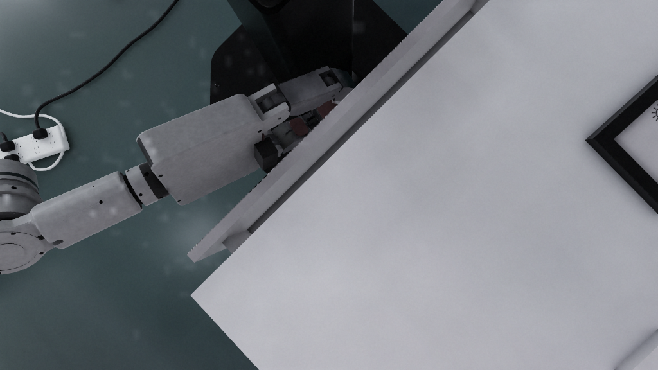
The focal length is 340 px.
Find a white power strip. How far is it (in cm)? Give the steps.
Pixel: (40, 142)
Endpoints: (29, 134), (37, 159)
Apparent span = √((37 − 29)² + (159 − 134)²) = 26 px
True span ≈ 9.0 cm
Depth = focal length × true span / apparent span = 340 × 9.0 / 26 = 117.7 cm
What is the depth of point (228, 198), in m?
1.17
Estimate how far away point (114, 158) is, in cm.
119.7
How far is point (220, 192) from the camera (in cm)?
117.2
